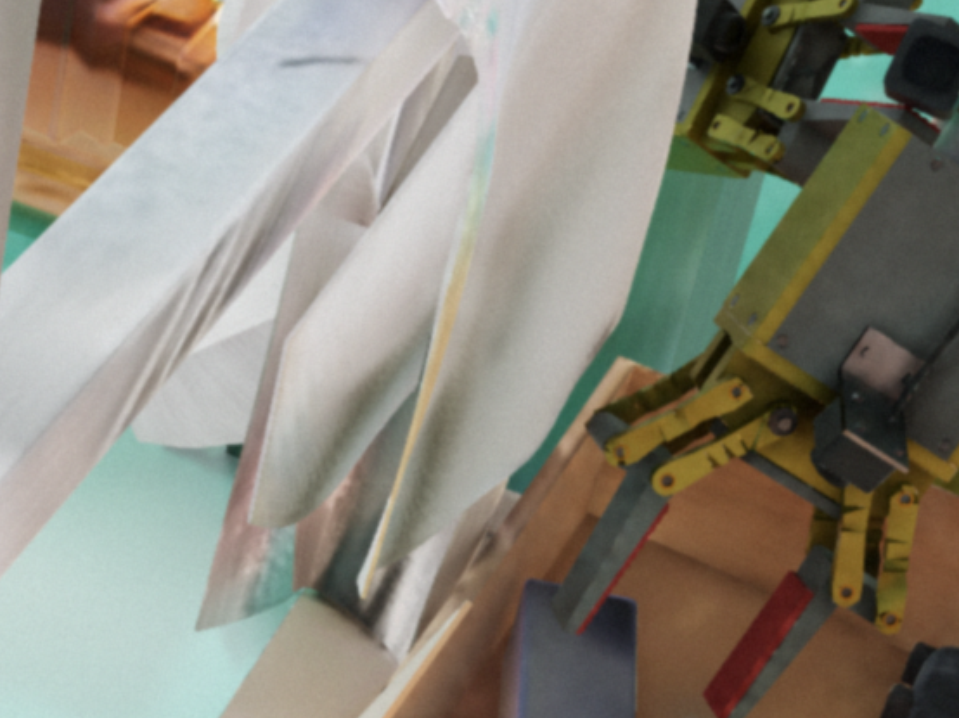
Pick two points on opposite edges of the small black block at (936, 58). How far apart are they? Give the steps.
Physical size ≈ 3.5 cm
Edge pixels: (914, 108), (950, 29)
Apparent size = sqrt((950 - 914)^2 + (108 - 29)^2) = 87 px
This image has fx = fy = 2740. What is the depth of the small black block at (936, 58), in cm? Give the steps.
Depth = focal length * physical size / apparent size = 2740 * 3.5 / 87 = 110.2 cm
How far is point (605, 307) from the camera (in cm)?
94.1
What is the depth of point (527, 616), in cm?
102.5
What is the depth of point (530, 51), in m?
0.877
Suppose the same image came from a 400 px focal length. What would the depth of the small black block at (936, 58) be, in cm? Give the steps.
Depth = focal length * physical size / apparent size = 400 * 3.5 / 87 = 16.1 cm
